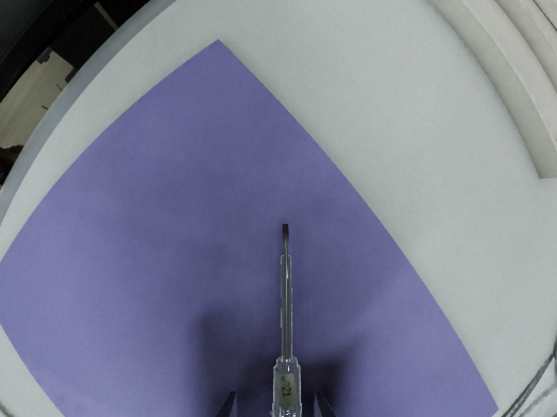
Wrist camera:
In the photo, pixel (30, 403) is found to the left of the gripper.
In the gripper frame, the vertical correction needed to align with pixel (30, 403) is 63 millimetres down.
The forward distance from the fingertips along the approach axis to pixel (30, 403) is 6 millimetres.
